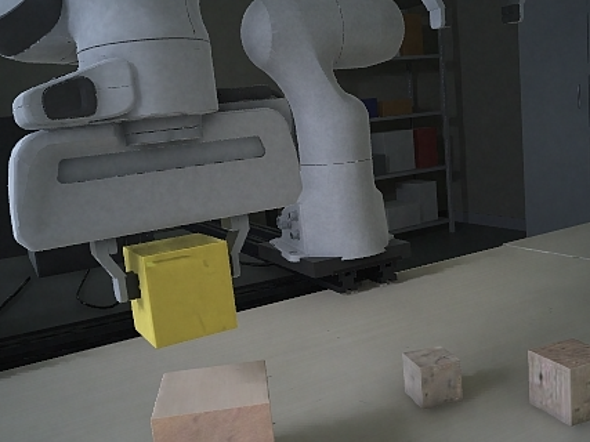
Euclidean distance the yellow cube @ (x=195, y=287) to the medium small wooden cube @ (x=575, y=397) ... 31.8 centimeters
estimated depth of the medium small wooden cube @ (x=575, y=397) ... 51.3 centimeters
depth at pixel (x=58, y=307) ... 100.6 centimeters
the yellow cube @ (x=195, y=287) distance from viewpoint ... 43.7 centimeters
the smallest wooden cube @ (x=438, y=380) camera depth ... 57.0 centimeters
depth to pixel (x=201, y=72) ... 41.8 centimeters
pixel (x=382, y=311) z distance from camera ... 85.8 centimeters
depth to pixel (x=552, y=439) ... 50.0 centimeters
